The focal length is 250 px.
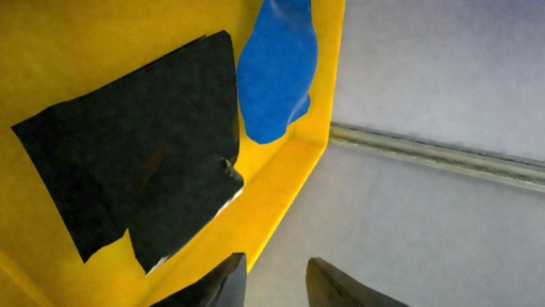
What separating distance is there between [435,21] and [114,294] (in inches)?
17.48

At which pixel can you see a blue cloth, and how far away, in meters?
(266, 110), 0.258 meters

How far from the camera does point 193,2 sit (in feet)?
0.595

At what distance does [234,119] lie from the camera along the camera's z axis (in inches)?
8.80

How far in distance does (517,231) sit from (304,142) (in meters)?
0.287

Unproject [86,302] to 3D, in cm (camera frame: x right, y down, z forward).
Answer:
(-11.9, 9.5, 16.2)

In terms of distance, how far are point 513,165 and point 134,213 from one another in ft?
1.413

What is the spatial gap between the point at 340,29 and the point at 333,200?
0.740 ft

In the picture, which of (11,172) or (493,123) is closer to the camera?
(11,172)

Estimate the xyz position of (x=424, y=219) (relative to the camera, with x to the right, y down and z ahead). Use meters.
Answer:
(0.191, 0.083, 0.321)

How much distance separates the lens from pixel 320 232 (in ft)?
1.010

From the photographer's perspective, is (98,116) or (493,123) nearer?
(98,116)

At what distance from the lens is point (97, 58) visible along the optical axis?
0.134m

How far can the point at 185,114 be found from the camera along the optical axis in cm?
17.2

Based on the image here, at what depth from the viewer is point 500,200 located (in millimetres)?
342

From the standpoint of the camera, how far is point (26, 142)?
0.103 metres

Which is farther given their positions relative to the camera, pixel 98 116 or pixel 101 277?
pixel 101 277

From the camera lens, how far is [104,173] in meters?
0.123
